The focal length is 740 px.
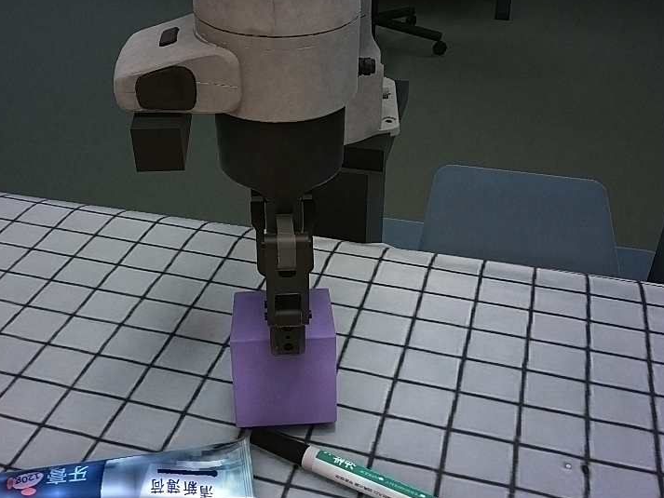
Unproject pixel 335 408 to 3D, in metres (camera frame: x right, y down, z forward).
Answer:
(0.003, 0.110, 0.513)

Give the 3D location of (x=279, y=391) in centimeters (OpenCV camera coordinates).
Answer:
(-3.5, 9.7, 50.3)

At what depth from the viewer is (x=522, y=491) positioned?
487 millimetres

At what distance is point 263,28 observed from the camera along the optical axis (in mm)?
353

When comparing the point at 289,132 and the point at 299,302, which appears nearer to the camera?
the point at 289,132

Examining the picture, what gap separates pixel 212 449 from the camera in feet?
1.632

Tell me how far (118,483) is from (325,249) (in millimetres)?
315

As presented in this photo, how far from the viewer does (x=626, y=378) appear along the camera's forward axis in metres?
0.572

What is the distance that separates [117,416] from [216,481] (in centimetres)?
10.6

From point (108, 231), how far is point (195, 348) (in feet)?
0.663

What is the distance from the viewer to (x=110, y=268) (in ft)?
2.246

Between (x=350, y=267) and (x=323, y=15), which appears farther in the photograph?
(x=350, y=267)

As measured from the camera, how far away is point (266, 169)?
40.8cm

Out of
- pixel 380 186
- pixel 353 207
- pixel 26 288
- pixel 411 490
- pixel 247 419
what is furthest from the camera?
pixel 380 186

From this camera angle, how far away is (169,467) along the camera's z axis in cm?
47.6

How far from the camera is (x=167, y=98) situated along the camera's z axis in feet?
1.252

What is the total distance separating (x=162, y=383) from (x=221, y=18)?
0.308m
